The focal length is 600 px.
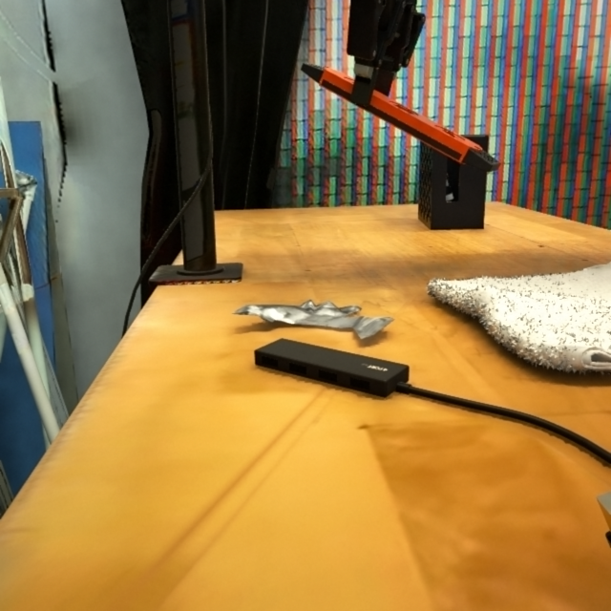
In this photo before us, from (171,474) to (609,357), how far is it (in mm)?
240

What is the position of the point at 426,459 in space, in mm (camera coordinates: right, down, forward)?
(52, 67, 261)

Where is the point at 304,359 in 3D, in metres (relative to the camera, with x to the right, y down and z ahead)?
(-0.001, 0.032, 0.352)

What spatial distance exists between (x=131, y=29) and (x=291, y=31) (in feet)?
1.108

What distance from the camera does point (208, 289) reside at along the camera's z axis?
1.868ft

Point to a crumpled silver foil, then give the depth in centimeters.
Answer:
(330, 311), 47.0 centimeters

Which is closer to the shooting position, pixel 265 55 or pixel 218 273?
pixel 218 273

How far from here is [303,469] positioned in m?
0.256

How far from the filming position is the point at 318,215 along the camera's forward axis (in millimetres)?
1099

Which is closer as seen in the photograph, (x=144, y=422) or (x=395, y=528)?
(x=395, y=528)

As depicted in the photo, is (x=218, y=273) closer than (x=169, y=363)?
No

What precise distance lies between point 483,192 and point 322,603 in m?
0.775

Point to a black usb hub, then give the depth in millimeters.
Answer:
[385,374], 327 millimeters

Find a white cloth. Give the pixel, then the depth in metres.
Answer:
(563, 331), 0.377 metres

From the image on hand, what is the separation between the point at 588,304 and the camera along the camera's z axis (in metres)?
0.441

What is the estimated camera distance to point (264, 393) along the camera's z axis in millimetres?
333

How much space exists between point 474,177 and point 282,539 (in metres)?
0.749

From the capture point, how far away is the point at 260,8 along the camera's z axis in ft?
4.121

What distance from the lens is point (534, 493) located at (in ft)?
0.771

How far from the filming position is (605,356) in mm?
331
